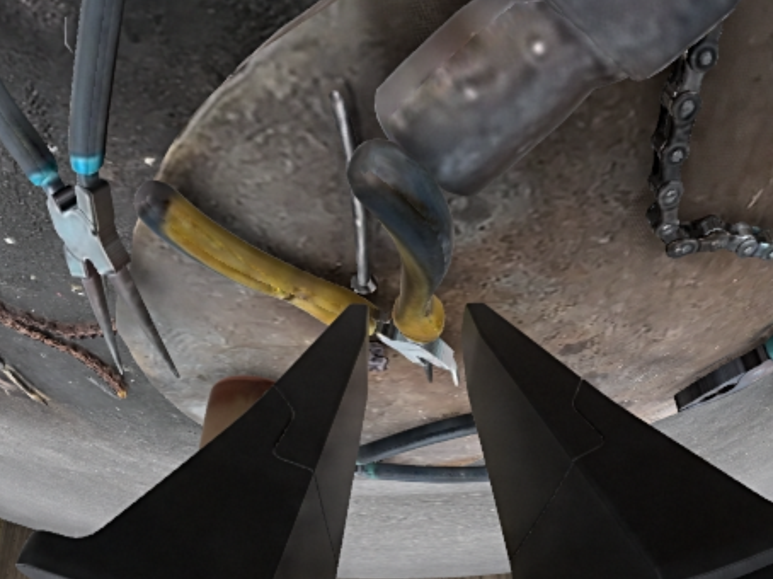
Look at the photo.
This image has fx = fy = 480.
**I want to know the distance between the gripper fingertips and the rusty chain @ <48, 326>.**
33.0 centimeters

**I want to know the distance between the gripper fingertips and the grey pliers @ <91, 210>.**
9.6 centimeters

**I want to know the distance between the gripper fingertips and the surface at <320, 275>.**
4.8 centimeters

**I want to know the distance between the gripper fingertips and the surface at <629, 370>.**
14.2 centimeters

